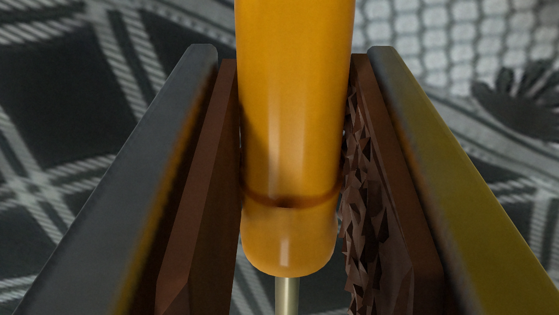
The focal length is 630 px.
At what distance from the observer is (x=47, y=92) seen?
17.6cm

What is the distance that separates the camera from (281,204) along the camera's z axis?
8.3 centimetres

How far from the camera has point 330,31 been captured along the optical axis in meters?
0.063

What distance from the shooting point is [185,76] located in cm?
7.1

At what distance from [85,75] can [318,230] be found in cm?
10.6

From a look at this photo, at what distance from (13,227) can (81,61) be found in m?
0.078

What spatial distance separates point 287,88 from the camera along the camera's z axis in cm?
6.9

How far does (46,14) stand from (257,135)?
106 millimetres

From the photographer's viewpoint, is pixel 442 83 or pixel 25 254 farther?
pixel 25 254

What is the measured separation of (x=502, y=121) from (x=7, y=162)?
0.496 ft

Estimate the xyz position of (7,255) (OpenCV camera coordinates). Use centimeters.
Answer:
(-9.7, 3.5, 22.6)

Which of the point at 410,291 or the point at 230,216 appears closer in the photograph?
the point at 410,291

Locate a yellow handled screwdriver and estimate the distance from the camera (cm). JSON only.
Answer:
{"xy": [294, 100], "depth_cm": 7.0}

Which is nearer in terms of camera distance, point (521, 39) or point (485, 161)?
point (521, 39)

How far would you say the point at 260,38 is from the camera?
0.210 ft

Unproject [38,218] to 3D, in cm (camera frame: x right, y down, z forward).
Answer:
(-8.1, 2.1, 21.3)

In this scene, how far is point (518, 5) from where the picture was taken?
0.532 feet

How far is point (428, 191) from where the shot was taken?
4.9 centimetres
